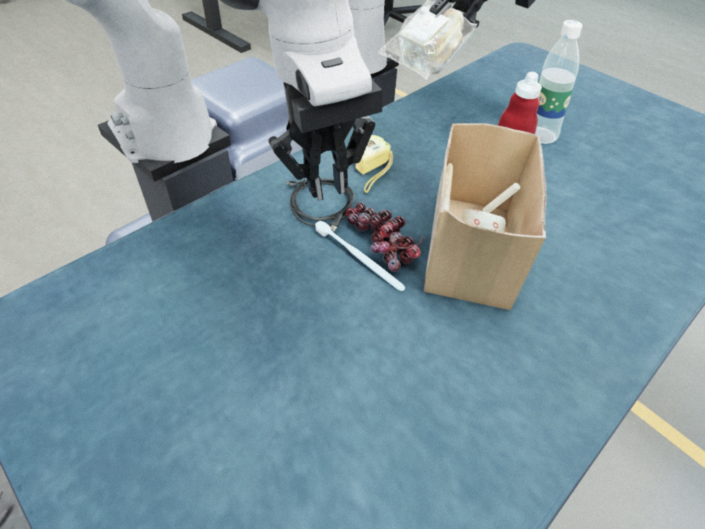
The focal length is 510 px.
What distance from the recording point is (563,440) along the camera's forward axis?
0.623 metres

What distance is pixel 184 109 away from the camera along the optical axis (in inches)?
35.51

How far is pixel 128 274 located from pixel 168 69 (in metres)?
0.343

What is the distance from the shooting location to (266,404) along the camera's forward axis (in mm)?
643

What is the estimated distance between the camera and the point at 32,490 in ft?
1.857

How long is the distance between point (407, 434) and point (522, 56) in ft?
3.538

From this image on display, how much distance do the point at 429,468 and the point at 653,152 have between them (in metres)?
0.830

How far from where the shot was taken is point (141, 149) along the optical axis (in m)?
0.927

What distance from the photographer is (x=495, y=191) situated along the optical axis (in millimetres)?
877

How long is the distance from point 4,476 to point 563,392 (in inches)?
54.13

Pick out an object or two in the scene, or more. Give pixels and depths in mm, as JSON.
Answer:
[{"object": "toothbrush", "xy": [323, 225], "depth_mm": 844}, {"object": "grapes", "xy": [401, 243], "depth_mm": 813}, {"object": "yellow tape measure", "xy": [374, 153], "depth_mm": 951}, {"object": "bread snack", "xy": [429, 40], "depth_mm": 791}, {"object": "cable", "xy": [350, 200], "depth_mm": 901}]

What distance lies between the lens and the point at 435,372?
68.1 cm

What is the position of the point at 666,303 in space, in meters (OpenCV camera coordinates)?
(0.475, 0.059, 0.774)

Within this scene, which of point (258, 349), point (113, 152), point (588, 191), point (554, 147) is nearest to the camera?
point (258, 349)

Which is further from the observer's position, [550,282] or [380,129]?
[380,129]

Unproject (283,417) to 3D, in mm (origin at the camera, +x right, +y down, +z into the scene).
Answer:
(-85, 189, 632)

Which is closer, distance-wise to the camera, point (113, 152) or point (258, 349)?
point (258, 349)

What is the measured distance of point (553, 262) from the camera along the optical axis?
82.5 centimetres
